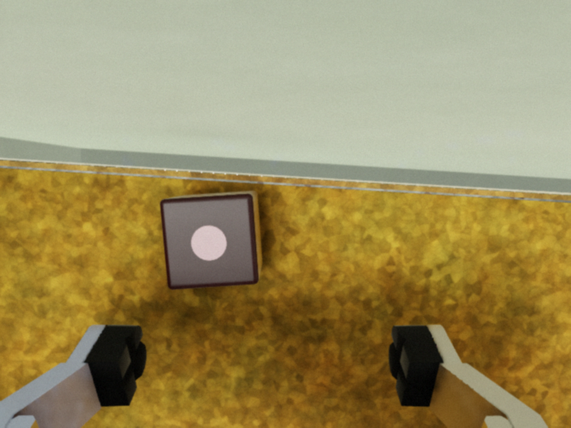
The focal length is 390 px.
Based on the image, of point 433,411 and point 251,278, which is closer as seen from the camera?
point 433,411

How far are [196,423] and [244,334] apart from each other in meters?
0.052

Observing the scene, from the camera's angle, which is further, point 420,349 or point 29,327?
point 29,327

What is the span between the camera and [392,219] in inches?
7.36

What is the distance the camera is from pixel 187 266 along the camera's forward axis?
5.95 inches

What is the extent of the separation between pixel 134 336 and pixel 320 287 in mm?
95

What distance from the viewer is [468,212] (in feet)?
0.615

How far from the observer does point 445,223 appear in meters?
0.188

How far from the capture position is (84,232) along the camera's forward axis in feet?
0.608

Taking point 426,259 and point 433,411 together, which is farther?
point 426,259

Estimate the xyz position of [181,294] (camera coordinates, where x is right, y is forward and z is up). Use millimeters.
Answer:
(-50, 189, -39)

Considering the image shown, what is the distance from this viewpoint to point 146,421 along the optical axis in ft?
0.639

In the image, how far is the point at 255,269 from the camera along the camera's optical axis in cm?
15.2

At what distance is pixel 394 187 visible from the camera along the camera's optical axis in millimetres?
185

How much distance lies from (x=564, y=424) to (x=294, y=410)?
0.138 m

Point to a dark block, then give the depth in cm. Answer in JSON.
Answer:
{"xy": [206, 244], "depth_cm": 15.0}

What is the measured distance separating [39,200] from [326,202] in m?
0.136

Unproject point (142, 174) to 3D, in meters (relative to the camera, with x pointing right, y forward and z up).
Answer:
(-0.067, 0.183, 0.019)
